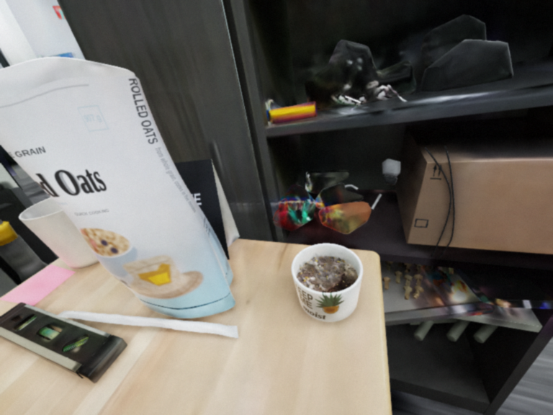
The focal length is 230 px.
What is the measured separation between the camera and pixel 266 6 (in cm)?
65.5

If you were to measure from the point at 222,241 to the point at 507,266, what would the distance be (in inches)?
28.15

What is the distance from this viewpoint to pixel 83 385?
9.93 inches

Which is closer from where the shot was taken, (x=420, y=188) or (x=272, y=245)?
(x=272, y=245)

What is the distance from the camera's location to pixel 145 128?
7.42 inches

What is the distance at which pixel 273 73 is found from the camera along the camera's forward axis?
0.722 meters

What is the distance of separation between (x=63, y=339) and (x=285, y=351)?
0.896 feet

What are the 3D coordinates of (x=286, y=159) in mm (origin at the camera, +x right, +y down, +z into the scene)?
(39, -178, 870)

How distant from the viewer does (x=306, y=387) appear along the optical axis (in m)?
0.221

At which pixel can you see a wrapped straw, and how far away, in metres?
(214,327), 0.278 metres

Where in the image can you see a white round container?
(343, 308)

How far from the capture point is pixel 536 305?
60.2 cm

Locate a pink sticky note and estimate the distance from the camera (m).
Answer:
(27,295), 0.386 m

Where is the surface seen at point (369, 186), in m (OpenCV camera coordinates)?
(0.412, -0.094, 1.037)

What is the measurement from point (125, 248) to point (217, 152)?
0.479 meters

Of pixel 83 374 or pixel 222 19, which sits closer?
pixel 83 374

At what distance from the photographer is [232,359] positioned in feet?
0.830

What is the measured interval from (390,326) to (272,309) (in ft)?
3.826

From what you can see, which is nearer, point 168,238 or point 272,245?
point 168,238

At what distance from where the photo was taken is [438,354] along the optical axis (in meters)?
1.051
